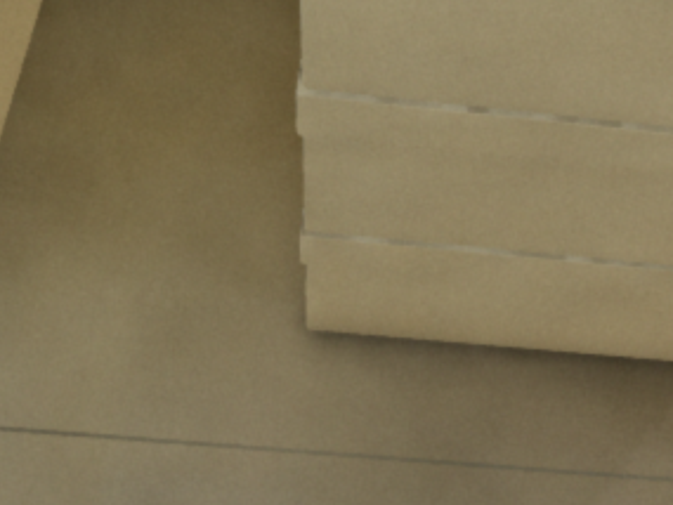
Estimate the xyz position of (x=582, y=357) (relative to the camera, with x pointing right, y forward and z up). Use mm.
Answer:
(126, 602, -55)

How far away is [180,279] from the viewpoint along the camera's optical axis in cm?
62.0

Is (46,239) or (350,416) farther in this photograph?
(46,239)

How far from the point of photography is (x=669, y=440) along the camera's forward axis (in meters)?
0.582

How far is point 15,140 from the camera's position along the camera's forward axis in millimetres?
655

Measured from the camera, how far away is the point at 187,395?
1.943 ft

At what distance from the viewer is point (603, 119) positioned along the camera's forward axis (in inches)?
16.08

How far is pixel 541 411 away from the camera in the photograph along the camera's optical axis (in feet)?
1.931

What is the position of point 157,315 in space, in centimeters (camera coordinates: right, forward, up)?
(-8.9, 61.1, -3.1)

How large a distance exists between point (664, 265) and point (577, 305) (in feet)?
0.188

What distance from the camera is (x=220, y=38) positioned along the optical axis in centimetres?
68.8

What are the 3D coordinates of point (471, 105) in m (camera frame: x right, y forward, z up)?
(0.047, 0.410, 0.052)

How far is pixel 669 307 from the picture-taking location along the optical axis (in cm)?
54.2

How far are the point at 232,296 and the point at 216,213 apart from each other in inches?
1.93

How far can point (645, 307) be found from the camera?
545 mm

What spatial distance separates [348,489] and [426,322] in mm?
87

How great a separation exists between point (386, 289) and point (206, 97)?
18.3 cm

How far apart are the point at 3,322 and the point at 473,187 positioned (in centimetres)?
26.7

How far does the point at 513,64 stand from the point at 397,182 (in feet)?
0.304
